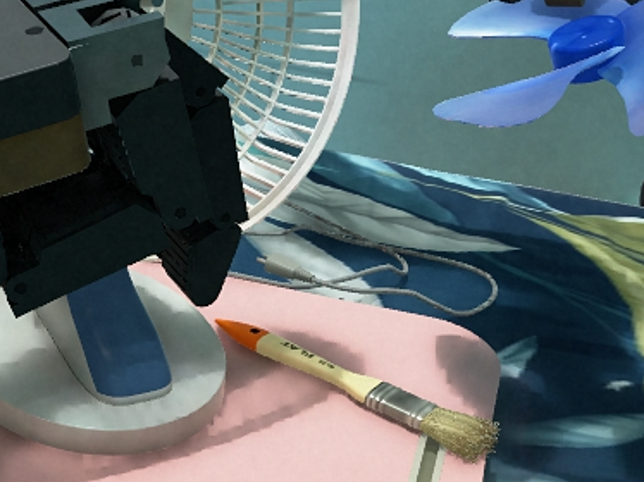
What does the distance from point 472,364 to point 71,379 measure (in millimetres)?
292

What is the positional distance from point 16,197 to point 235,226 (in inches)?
3.93

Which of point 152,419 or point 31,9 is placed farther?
point 152,419

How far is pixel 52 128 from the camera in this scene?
1.153ft

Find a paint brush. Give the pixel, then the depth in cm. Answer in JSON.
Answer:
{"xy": [410, 407], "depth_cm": 86.0}

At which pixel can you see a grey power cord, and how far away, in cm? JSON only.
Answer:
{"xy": [274, 260], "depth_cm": 103.2}

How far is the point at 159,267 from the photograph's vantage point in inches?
40.00

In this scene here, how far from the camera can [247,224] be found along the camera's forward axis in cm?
77.7

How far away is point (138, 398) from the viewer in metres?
0.807

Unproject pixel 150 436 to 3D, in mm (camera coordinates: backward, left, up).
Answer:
(-795, 104, -118)

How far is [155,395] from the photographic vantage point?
0.814 meters

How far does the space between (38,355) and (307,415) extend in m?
0.178

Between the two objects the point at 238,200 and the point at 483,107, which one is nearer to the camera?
the point at 238,200

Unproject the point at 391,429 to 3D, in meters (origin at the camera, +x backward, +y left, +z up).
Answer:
(-0.856, -0.045, -0.122)

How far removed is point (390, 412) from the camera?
0.861 meters

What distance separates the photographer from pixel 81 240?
381 millimetres

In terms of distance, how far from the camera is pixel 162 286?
94.9cm

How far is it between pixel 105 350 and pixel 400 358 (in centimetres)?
22.9

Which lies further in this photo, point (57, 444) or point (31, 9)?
point (57, 444)
